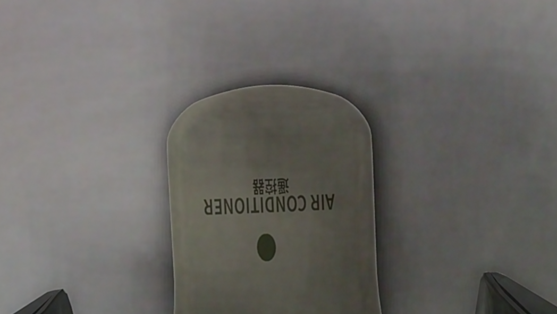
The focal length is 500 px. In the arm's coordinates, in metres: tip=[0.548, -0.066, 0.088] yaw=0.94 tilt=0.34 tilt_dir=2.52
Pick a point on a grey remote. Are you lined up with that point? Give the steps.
Grey remote: at (233, 191)
Going straight down, the gripper lands at: (271, 285)
Offset right in the picture: about -0.006 m
Offset up in the picture: about 0.020 m
Picture right, in the arm's axes = (cos(yaw), sin(yaw)) = (cos(0.94), sin(0.94)) = (0.590, 0.808)
Picture up, in the arm's axes = (-sin(yaw), cos(yaw)) = (-0.808, 0.590)
Move = offset right * picture right + offset up * picture up = -0.006 * (0.590, 0.808) + 0.020 * (-0.808, 0.590) = (-0.020, 0.007) m
Target = tip + move = (0.548, -0.066) + (-0.020, 0.007) = (0.528, -0.059) m
Distance to move = sqrt((-0.020)^2 + 0.007^2) = 0.021 m
Lined up (within 0.02 m)? 0.021 >= 0.02, so no
